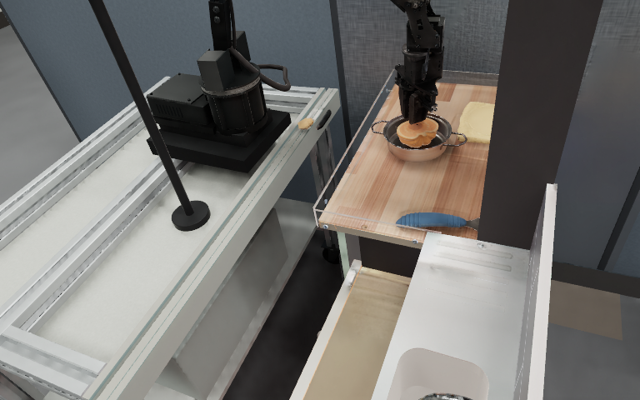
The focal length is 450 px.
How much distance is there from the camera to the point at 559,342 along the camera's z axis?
96.6cm

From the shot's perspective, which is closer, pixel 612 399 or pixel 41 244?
pixel 41 244

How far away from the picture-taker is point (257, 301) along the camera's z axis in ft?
2.942

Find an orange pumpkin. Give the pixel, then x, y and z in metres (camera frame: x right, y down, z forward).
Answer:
(410, 137), at (0.132, -0.092, 0.653)

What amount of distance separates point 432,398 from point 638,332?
0.914m

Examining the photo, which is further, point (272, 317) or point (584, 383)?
point (272, 317)

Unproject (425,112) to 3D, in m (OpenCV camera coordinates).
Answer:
(0.151, -0.125, 0.644)

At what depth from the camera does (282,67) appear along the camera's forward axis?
0.759 meters

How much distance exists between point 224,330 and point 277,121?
38.0 centimetres

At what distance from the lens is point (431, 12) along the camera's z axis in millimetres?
577

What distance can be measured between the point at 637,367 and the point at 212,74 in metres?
0.985

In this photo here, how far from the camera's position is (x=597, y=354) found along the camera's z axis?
3.071ft

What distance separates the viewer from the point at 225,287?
77.6 cm

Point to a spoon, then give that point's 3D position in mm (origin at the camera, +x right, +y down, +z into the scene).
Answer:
(432, 217), at (138, 21, 548)

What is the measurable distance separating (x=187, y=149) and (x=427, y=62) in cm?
40.1

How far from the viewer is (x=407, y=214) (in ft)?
1.850

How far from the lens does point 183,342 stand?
697 millimetres

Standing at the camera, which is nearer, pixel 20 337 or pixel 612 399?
pixel 20 337

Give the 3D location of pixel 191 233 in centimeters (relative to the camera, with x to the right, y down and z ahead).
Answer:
(-19.5, 5.1, 67.9)
